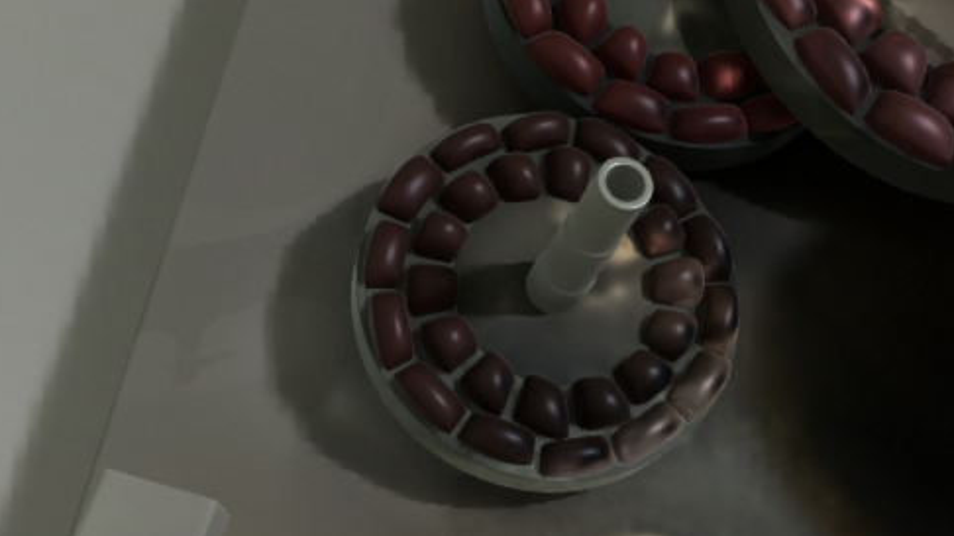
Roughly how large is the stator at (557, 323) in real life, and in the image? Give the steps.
Physical size ≈ 11.7 cm
Edges: (433, 140), (652, 461)
Size in the image = √((652 - 433)² + (461 - 140)²) = 389 px
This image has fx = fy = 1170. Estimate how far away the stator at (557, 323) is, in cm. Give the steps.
Depth = focal length · physical size / size in the image = 1170 · 11.7 / 389 = 35.2 cm
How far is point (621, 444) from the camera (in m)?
0.337
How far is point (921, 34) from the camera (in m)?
0.381
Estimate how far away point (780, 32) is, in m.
0.366
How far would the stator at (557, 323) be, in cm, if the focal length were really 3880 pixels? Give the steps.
Depth = focal length · physical size / size in the image = 3880 · 11.7 / 389 = 116.7 cm
